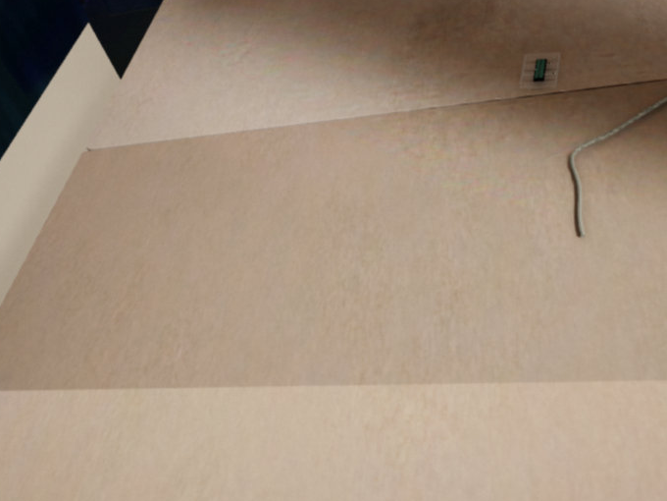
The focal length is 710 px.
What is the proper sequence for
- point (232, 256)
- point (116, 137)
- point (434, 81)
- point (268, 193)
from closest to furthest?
point (232, 256) → point (268, 193) → point (434, 81) → point (116, 137)

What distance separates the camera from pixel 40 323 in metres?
0.78

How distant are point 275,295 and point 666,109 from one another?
18.18 inches

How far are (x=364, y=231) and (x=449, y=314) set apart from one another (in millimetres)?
146

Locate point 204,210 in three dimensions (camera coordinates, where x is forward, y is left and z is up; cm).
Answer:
(83.8, 15.2, 4.7)

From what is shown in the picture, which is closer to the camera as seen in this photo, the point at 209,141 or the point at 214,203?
the point at 214,203

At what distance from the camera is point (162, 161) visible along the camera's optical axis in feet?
3.04

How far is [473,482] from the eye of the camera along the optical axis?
1.785 feet

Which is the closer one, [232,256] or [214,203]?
[232,256]

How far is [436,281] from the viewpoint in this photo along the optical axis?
0.68m

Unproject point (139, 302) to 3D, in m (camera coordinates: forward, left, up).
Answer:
(0.764, 0.208, -0.055)

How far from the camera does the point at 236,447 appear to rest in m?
0.62

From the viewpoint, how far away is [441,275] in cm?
68.6

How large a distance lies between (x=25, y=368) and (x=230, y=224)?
0.864 ft

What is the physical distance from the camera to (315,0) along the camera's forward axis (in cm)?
110.7

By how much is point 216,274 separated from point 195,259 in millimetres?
39

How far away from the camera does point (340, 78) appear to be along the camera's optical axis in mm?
949
